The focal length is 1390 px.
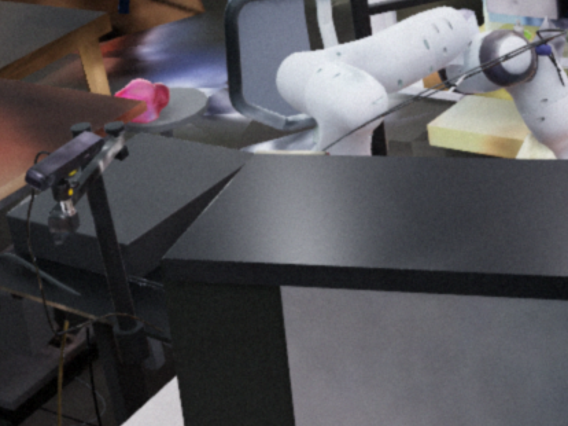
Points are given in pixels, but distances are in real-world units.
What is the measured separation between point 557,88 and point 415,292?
122.4 cm

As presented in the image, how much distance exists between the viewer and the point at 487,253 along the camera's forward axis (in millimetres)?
1453

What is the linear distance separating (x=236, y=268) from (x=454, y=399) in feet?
0.894

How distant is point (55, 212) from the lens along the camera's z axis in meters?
2.180

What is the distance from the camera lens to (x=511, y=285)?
1.408 m

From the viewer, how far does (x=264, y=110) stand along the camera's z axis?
357.0cm

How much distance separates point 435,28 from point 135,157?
0.906 metres

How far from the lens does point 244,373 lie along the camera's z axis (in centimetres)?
155.7

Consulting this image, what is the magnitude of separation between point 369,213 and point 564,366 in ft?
0.954

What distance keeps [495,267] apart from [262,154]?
1.529ft

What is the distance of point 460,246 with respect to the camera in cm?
147.5

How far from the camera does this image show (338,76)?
7.736 feet

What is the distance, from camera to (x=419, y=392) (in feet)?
4.899

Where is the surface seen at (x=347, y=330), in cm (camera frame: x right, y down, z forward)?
(6.9, 12.6, 148.9)

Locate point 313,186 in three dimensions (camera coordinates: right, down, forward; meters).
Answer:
(0.036, -0.032, 1.676)

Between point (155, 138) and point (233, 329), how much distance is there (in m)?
1.706

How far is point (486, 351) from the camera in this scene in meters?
1.448

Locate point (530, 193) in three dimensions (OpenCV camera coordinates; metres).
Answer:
(0.282, -0.023, 1.591)
